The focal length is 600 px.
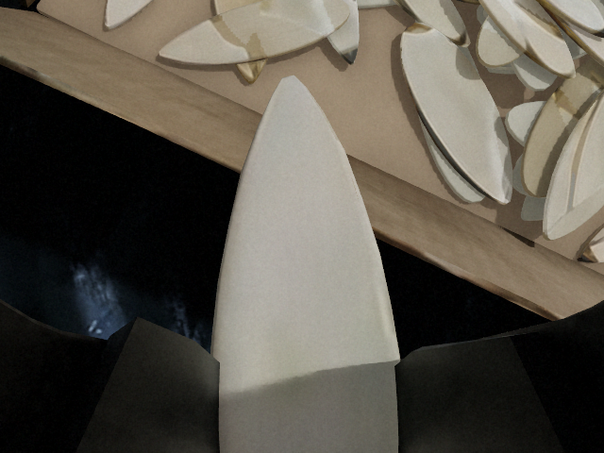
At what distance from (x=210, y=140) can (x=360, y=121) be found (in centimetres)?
11.2

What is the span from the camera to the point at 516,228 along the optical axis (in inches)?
10.34

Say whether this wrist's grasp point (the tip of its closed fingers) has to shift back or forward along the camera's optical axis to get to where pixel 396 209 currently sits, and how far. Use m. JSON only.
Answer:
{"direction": "forward", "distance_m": 0.096}

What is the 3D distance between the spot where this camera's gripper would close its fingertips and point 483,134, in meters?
0.19

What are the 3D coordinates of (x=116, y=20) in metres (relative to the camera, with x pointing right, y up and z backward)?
(-0.080, 0.089, -0.257)

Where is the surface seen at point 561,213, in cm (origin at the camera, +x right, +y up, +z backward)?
(10.3, 0.5, -23.9)

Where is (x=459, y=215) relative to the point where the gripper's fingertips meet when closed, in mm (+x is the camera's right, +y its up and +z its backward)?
(63, 25, -141)

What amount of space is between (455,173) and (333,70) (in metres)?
0.07

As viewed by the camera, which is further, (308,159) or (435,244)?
(435,244)

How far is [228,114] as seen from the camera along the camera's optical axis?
0.726 ft

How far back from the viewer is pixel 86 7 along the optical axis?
0.858 ft

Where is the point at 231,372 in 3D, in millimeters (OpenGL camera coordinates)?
(-11, -23, -95)

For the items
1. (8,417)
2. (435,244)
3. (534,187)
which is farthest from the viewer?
(534,187)

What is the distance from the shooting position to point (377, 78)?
268 mm

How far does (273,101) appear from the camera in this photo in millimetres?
97

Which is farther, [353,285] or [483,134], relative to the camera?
[483,134]

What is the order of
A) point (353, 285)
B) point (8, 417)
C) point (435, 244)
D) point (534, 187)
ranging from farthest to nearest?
point (534, 187)
point (435, 244)
point (353, 285)
point (8, 417)

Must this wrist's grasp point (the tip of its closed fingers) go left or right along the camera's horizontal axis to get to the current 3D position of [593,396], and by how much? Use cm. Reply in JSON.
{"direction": "right", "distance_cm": 1.8}

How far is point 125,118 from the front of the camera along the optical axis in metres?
0.15

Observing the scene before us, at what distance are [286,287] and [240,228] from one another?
0.01 m

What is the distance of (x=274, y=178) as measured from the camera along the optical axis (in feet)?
0.32

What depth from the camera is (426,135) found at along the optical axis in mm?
262

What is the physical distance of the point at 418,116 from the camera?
0.875 ft

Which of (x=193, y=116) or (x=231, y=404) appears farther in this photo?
(x=193, y=116)

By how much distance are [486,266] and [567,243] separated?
0.357ft

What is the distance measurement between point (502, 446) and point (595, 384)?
1.2cm
